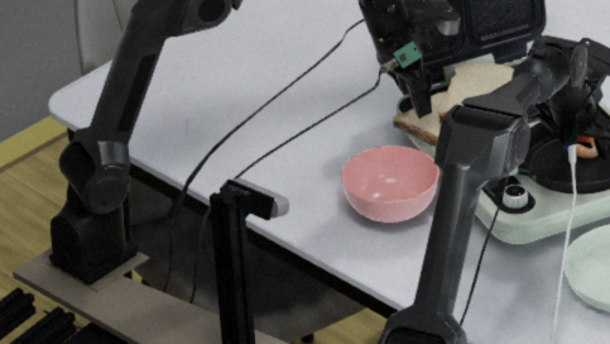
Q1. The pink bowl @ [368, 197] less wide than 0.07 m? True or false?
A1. False

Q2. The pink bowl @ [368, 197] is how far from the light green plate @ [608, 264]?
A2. 0.4 m

